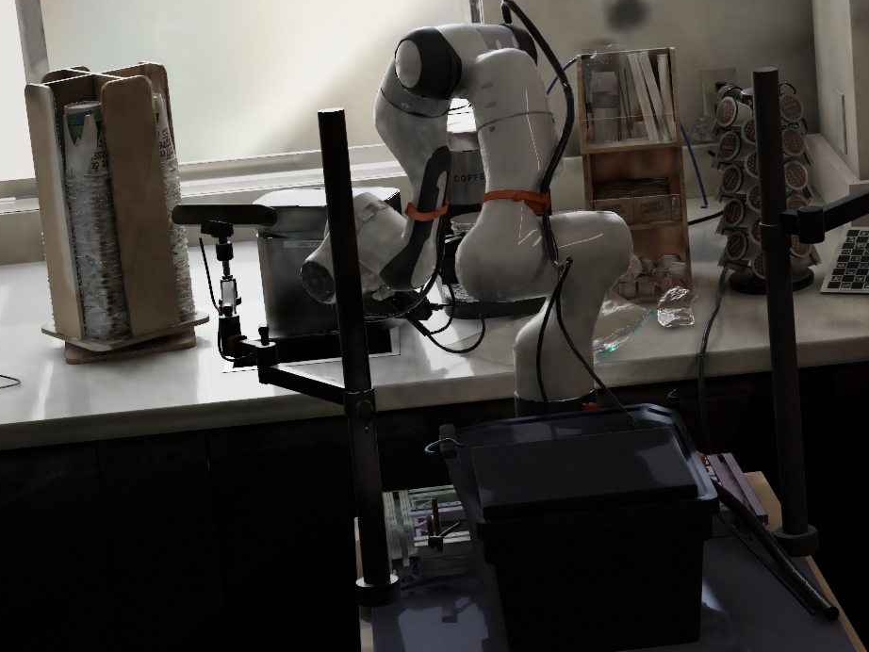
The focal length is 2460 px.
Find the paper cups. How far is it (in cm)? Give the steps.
Position in the image: (105, 239)
Endpoints: (82, 133), (108, 340)
Apparent size = √((108 − 82)² + (340 − 133)²) = 209 px
Real size ≈ 34.9 cm
Distance = focal length × real size / apparent size = 2460 × 34.9 / 209 = 410.8 cm
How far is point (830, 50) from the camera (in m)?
4.629
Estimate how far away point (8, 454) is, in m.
3.819
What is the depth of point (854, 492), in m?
3.935
